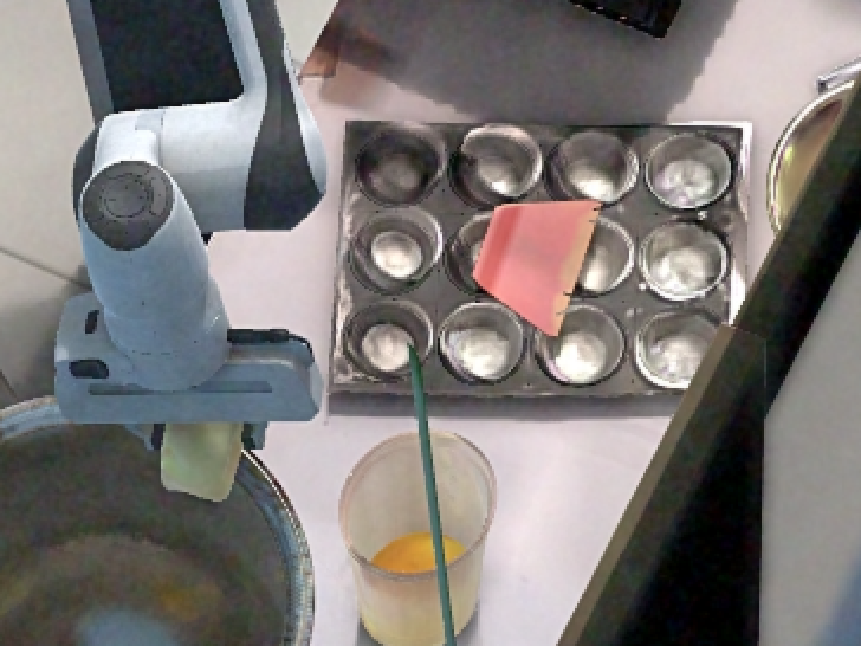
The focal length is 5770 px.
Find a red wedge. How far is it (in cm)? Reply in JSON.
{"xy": [552, 259], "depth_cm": 483.8}
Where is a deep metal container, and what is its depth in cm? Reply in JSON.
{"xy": [8, 644], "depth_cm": 470.5}
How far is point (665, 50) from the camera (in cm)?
493.7
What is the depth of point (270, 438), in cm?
480.8
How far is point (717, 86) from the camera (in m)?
4.922
